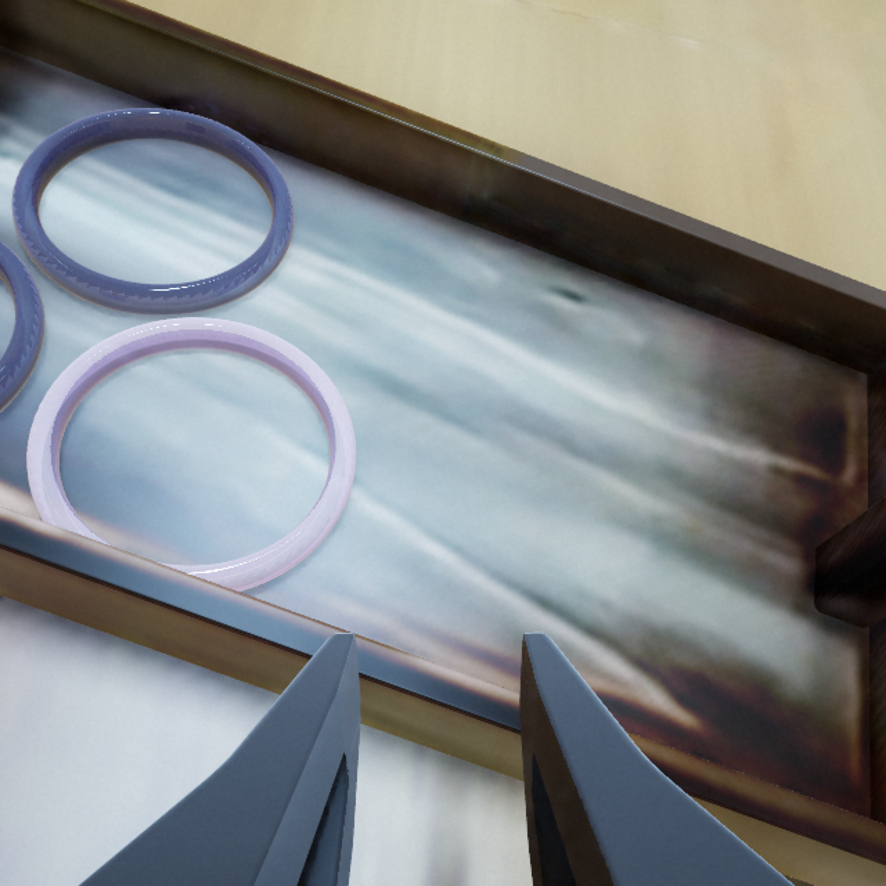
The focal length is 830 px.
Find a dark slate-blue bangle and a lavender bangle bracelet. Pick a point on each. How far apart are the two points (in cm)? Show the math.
Dark slate-blue bangle: pixel (277, 242), depth ≈ 21.3 cm
Lavender bangle bracelet: pixel (194, 338), depth ≈ 19.6 cm
Offset across the image ≈ 3.1 cm
Depth offset = 21.3 - 19.6 = 1.7 cm
Straight-line distance = √(offset across the image² + depth offset²) = √(3.1² + 1.7²) = 3.5 cm
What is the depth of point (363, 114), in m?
0.224
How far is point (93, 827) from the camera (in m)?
0.153
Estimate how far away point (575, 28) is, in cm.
32.3
